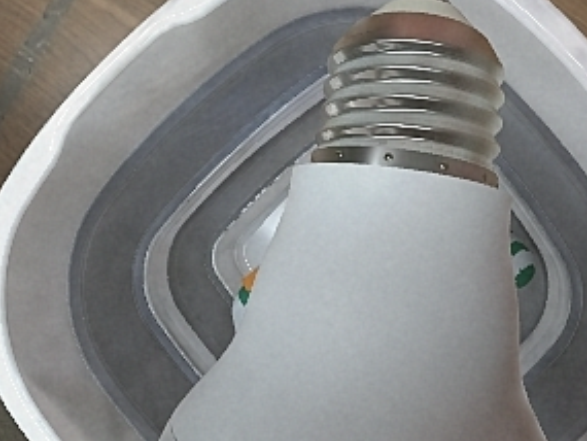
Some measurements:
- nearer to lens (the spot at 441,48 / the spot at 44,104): The spot at 441,48.
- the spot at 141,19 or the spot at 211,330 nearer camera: The spot at 211,330.
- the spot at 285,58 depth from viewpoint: 22.1 centimetres.
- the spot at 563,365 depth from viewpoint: 23.1 centimetres.
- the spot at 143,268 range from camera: 26.8 centimetres.
